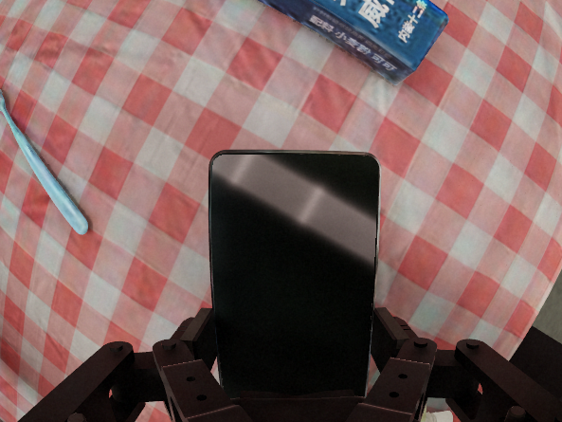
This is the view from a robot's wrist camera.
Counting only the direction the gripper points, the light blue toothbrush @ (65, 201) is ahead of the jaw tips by 67 mm.
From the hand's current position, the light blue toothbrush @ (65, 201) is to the left.
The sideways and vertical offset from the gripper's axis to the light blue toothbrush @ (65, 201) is 173 mm left and 59 mm up.
